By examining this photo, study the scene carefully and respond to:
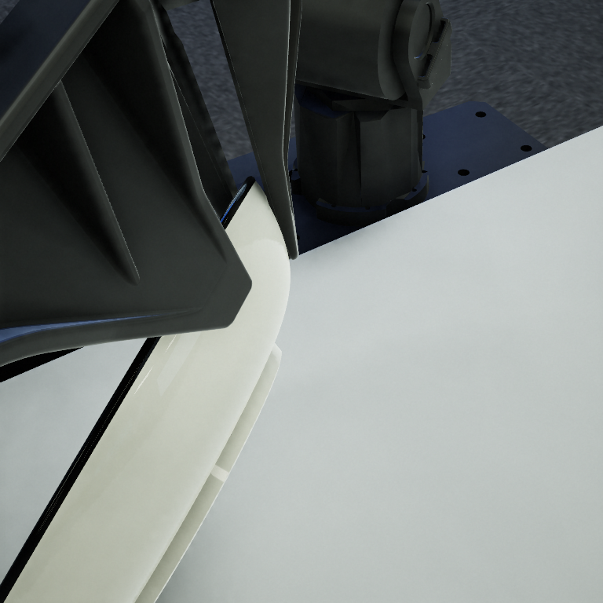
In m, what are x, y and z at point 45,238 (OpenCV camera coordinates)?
(-0.042, -0.010, 0.191)

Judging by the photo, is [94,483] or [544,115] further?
[544,115]

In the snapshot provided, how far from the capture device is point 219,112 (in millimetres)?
2035

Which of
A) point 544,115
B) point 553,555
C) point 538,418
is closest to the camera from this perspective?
point 553,555

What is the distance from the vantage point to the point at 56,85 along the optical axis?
0.17 m

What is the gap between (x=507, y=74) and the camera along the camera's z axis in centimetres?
208.7

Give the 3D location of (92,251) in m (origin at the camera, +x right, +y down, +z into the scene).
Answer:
(-0.036, -0.009, 0.200)

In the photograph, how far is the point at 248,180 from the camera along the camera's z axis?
12.02 inches

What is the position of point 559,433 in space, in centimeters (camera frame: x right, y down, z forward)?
(9.6, 4.9, 43.2)

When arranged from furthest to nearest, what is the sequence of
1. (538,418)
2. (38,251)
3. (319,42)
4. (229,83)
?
(229,83) > (319,42) > (538,418) > (38,251)

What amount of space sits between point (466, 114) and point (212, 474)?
39.9 centimetres

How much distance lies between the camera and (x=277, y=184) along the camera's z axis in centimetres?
30.9

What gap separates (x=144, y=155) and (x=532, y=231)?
343 mm

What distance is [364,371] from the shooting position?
1.516ft

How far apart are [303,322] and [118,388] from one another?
9.67 inches

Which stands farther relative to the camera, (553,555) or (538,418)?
(538,418)

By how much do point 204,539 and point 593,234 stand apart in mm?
232

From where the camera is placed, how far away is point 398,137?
54.5cm

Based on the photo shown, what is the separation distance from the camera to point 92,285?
7.88 inches

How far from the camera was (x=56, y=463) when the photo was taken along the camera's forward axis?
1.422 ft

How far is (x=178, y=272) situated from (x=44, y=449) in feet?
0.79

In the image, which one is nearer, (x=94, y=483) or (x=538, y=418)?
(x=94, y=483)

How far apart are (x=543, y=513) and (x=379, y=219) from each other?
0.656 feet
